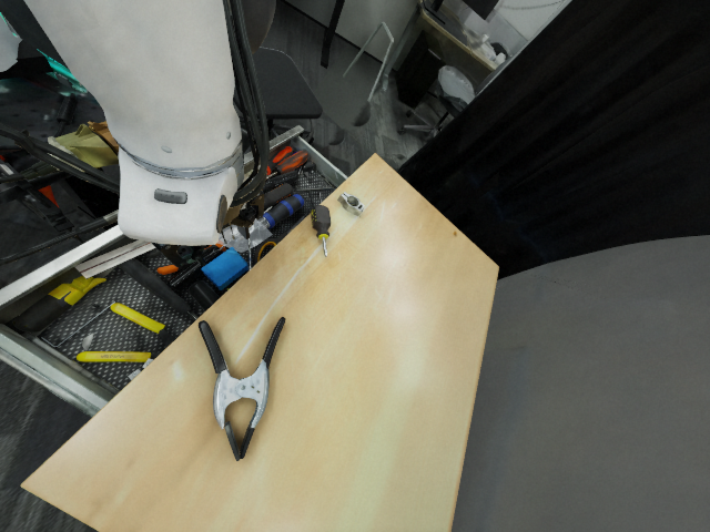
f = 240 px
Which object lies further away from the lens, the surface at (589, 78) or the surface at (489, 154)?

the surface at (489, 154)

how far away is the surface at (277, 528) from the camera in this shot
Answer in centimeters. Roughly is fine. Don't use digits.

twenty-six centimetres

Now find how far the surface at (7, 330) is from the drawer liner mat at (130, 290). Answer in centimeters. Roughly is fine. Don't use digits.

twelve centimetres

